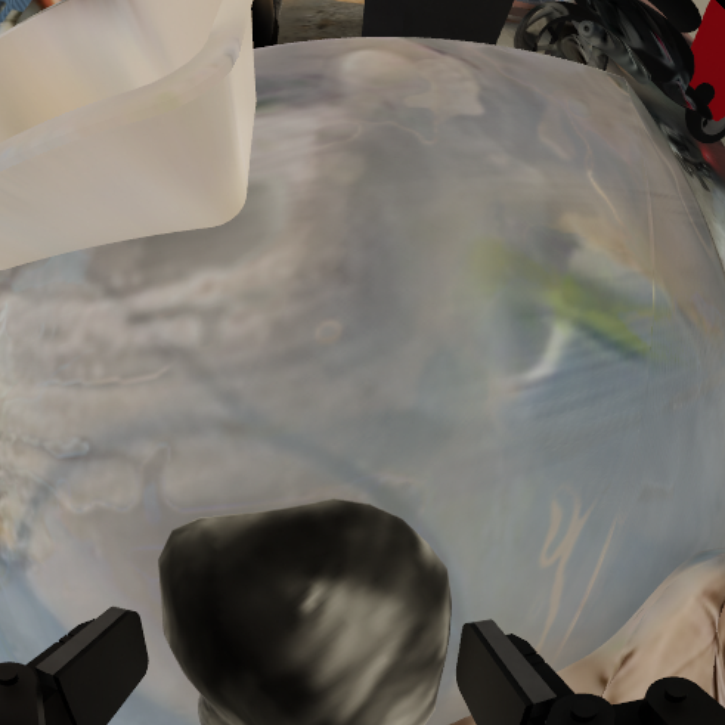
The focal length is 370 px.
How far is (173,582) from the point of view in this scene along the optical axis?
76 mm

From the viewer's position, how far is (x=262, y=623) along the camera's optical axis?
0.068 meters

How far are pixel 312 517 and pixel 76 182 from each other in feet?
0.335

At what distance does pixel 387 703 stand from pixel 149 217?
15.1 centimetres

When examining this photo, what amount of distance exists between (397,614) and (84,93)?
0.679 feet

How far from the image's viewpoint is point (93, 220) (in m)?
0.083

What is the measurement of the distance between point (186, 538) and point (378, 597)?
2.03 inches

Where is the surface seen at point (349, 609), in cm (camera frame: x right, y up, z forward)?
(-0.2, -5.7, 7.4)

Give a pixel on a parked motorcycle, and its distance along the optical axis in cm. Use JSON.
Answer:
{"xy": [570, 45], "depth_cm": 95.4}

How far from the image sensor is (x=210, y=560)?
77 millimetres

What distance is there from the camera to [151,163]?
65 millimetres

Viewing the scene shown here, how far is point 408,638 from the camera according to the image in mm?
74

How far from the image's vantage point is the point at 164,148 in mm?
61

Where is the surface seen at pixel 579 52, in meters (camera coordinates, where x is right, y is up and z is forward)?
(0.907, 1.264, 0.977)

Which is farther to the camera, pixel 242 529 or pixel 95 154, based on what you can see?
pixel 242 529

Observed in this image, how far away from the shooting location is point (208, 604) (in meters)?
0.073

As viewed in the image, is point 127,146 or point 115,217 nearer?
point 127,146

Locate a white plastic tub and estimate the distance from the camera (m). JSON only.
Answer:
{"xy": [33, 172], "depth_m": 0.053}
